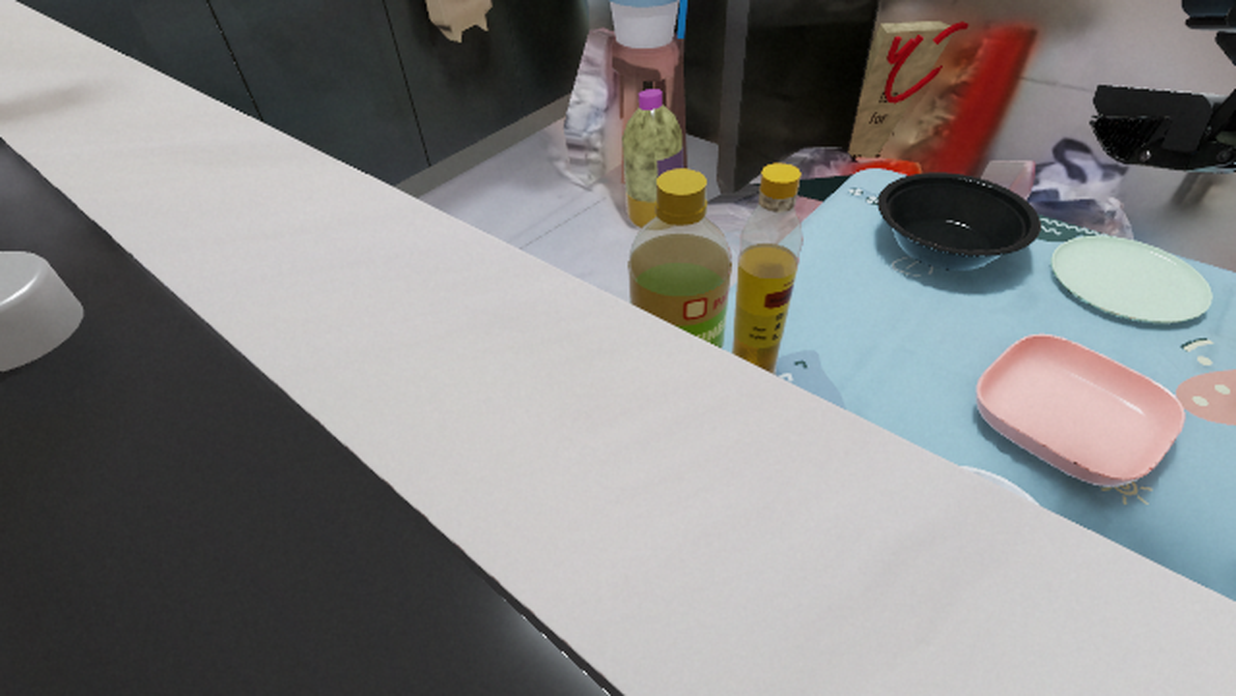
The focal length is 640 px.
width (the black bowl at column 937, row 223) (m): 0.155
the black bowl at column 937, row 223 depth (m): 0.741
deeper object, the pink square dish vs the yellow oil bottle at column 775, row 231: pink square dish
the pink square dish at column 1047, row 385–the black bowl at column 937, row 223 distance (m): 0.254
